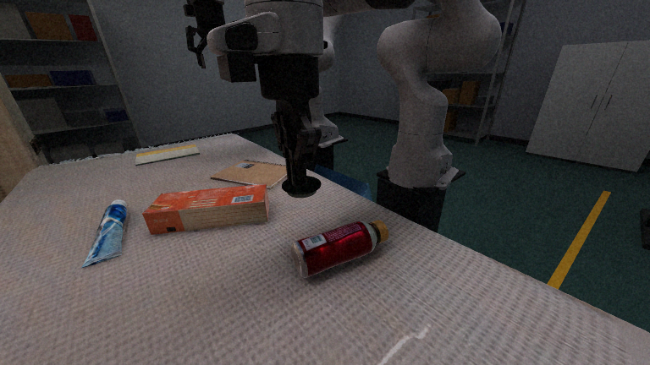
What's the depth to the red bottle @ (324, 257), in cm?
35.7 cm

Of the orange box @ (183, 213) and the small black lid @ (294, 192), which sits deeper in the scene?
The orange box

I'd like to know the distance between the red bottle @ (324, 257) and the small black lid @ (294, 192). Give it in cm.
10.7 cm

